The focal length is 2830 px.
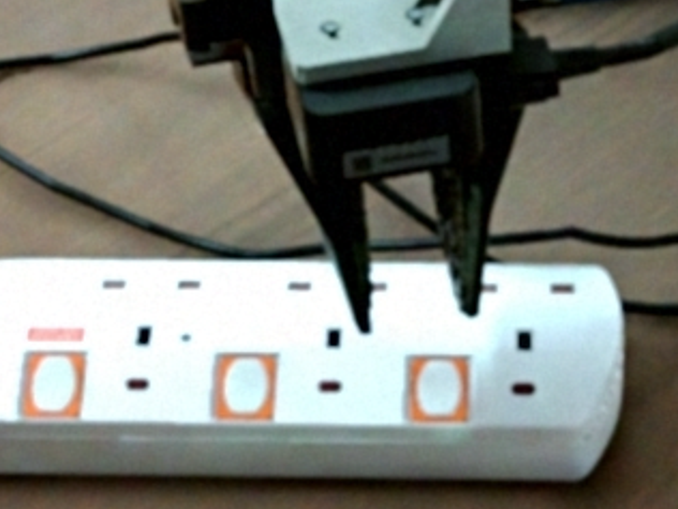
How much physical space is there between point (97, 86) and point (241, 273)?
14.0 centimetres

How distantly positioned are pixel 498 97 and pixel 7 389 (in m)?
0.201

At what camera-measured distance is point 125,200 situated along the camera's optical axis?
899 millimetres

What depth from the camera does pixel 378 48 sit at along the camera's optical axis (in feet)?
2.154

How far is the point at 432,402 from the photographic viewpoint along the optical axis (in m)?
0.791

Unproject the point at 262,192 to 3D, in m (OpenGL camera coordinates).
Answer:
(-0.024, 0.020, -0.901)

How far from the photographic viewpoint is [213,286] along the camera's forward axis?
2.707ft

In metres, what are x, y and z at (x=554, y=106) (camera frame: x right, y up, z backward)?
(0.071, 0.049, -0.929)

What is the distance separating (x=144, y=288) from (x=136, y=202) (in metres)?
0.078

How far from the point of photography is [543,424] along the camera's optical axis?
2.577 feet

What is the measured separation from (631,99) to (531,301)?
138 millimetres

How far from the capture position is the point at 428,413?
31.07 inches

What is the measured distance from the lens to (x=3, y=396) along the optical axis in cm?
79.8

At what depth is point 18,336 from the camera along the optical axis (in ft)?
2.661
